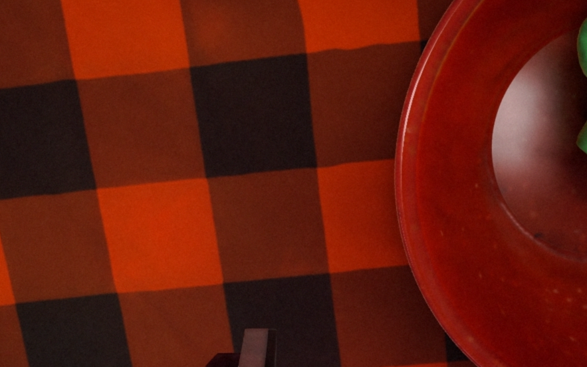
Question: How far from the camera would you say the surface at column 568, row 55 is (cm)?
Answer: 25.7 cm

Question: How far from the camera would you say the surface at column 433, row 139 is (cm)?
Answer: 24.3 cm

Question: How far from the camera would you say the surface at column 512, row 184 is (cm)?
Answer: 26.7 cm

Question: How far from the camera would you say the surface at column 94, row 288 is (cm)?
Answer: 28.2 cm

Question: How far from the camera would you say the surface at column 525, row 161 is (cm)?
Answer: 26.5 cm

Question: How far from the camera would you say the surface at column 44, row 31 is (cm)?
Answer: 26.2 cm

Question: How far does the camera sit from the surface at column 114, row 54 (cm)?
Answer: 26.3 cm

